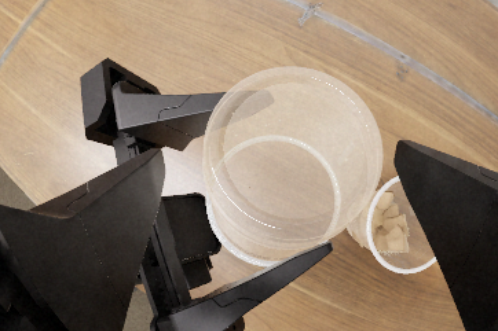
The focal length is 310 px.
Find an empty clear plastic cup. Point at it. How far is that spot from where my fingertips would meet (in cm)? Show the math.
Where the fingertips would meet: pixel (283, 159), depth ≈ 11.0 cm
Empty clear plastic cup: pixel (263, 139), depth ≈ 10.1 cm
Ahead = object depth - fingertip depth = 10.1 - 11.0 = -0.9 cm
Right of the fingertips ≈ -0.7 cm
Down from the fingertips ≈ -0.8 cm
Distance = √(ahead² + right² + down²) = √((-0.9)² + (-0.7)² + (-0.8)²) = 1.4 cm
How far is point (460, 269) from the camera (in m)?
0.069
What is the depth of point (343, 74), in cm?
42.0
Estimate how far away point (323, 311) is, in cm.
33.9
